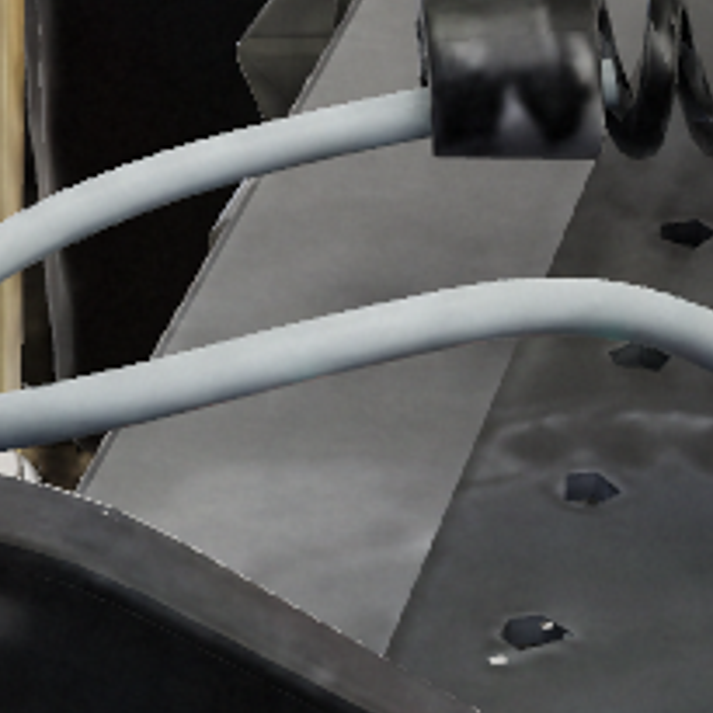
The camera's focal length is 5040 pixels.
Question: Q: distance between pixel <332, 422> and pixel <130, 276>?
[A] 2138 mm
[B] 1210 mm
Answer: [B]

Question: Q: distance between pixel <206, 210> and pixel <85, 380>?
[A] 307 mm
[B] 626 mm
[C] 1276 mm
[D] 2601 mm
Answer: [C]

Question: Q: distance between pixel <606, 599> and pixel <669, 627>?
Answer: 7 mm

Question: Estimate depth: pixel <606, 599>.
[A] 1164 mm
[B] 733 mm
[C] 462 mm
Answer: [C]

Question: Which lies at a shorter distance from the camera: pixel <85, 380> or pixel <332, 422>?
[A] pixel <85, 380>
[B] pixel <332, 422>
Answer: [A]

